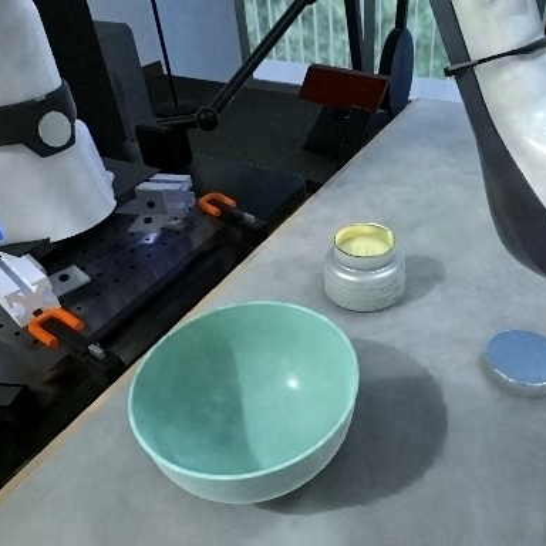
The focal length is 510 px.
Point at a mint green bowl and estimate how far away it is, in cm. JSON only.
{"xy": [280, 418], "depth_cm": 38.9}
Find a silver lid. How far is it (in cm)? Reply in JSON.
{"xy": [528, 359], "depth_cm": 41.8}
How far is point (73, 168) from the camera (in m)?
0.53
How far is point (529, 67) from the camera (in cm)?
24.7
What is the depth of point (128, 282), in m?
0.54
